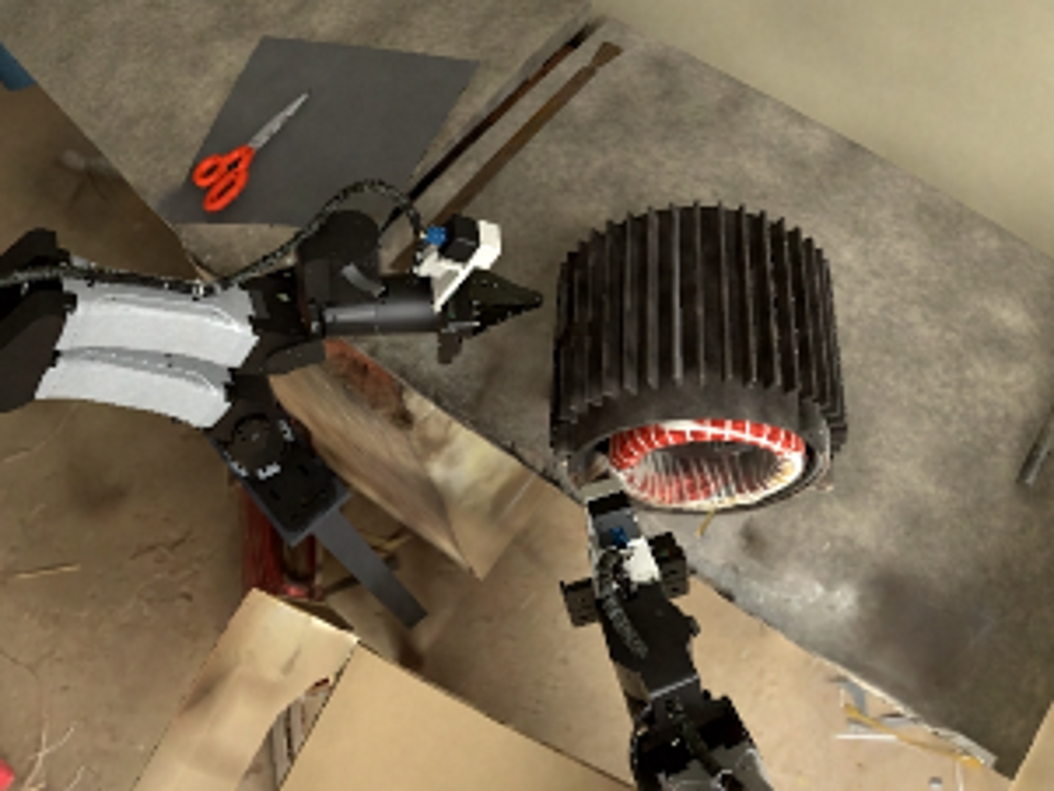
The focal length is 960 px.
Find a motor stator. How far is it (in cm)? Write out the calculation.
Position in the image: (684, 425)
Edge pixels: (553, 369), (839, 369)
Size in the image = 839 − 553 = 286 px
True size ≈ 23.9 cm
Distance = focal length × true size ÷ size in the image = 960 × 23.9 ÷ 286 = 80.2 cm
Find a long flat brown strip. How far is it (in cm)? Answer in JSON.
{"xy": [519, 141], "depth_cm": 115.3}
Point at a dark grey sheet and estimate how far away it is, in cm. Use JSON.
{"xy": [369, 120], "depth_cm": 115.4}
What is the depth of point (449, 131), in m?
1.152
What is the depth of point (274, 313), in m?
0.777
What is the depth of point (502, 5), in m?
1.263
